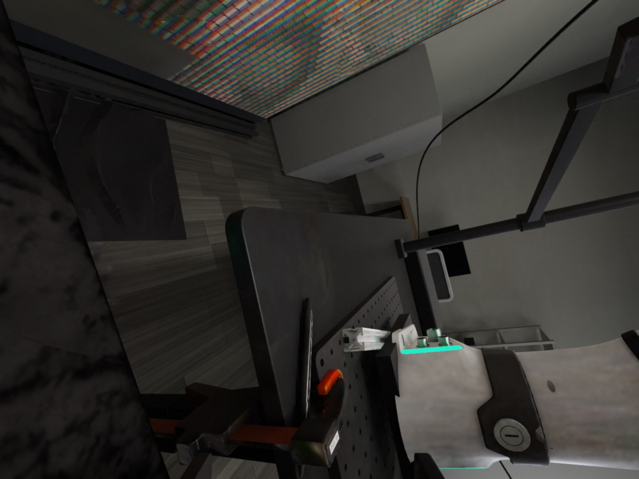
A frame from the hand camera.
Measure how far the spot at pixel 182,263 and the dark grey rod seen at 306,335 are from each other. [inches]
Answer: About 43.8 in
Please identify which of the spot at pixel 182,263 and the dark grey rod seen at 306,335 is nearest the camera.
Answer: The dark grey rod seen at 306,335
Work out how far the spot at pixel 128,153 is from the spot at pixel 522,409. [inches]
Answer: About 53.7 in
What's the range from the camera to the spot at pixel 346,18? [inches]
Answer: About 43.8 in
I want to know how far the spot at pixel 439,401 is from the camera. [inches]
Answer: About 12.6 in
farther from camera: the spot at pixel 298,3 or the spot at pixel 522,409?
Answer: The spot at pixel 298,3
Find which of the spot at pixel 26,299 and the spot at pixel 128,153 lies farther from the camera.
Answer: The spot at pixel 128,153
